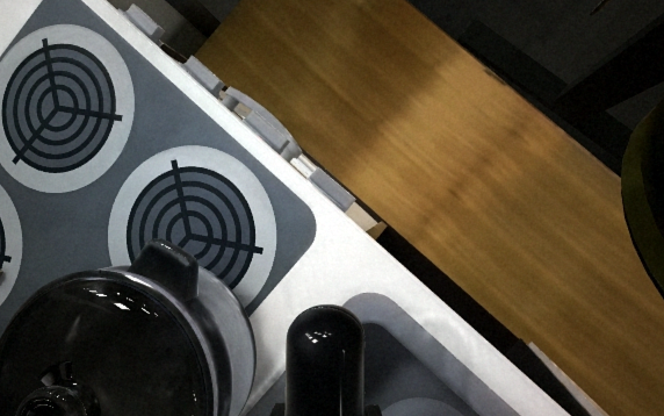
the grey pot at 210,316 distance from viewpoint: 20.7 cm
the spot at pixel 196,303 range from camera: 20.5 cm
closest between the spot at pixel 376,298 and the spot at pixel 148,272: The spot at pixel 148,272
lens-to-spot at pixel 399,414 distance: 30.0 cm
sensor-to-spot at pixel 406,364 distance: 30.0 cm
